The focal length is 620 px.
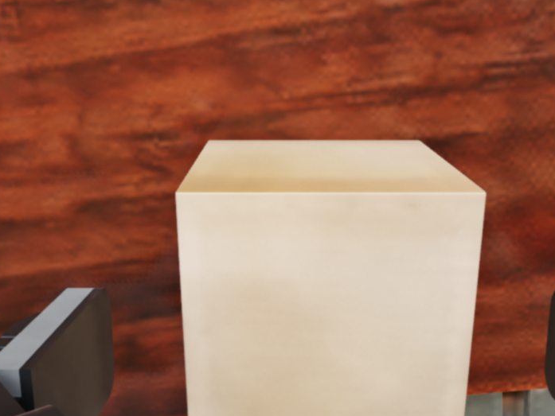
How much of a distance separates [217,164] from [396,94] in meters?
0.058

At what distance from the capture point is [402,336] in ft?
0.420

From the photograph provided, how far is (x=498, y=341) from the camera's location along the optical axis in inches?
7.60

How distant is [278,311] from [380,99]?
0.243ft

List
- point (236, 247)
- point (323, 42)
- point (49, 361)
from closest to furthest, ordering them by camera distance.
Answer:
point (49, 361) → point (236, 247) → point (323, 42)

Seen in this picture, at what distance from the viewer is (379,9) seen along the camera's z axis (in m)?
0.165

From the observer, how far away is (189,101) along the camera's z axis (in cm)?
17.2

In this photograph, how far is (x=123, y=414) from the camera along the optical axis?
20.1 centimetres

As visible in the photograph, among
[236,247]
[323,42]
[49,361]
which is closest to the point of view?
[49,361]

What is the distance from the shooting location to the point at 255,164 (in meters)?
0.144

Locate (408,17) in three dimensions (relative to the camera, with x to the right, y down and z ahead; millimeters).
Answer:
(35, -51, 166)

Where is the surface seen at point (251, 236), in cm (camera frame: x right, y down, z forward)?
(-0.5, 0.6, 12.2)

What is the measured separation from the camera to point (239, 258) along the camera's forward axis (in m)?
0.123

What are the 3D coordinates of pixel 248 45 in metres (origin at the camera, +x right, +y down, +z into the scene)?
(-0.008, -0.044, 0.168)

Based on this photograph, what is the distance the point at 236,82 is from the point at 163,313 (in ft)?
0.243

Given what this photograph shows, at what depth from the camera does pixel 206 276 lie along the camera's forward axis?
0.124 metres

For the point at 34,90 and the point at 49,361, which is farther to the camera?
the point at 34,90

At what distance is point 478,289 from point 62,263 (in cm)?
12.6

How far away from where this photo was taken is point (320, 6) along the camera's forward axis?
6.49 inches

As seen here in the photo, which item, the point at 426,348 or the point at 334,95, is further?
the point at 334,95

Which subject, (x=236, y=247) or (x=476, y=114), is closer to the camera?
(x=236, y=247)

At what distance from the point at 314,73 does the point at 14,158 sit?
0.088 meters

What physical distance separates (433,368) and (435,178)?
40 mm
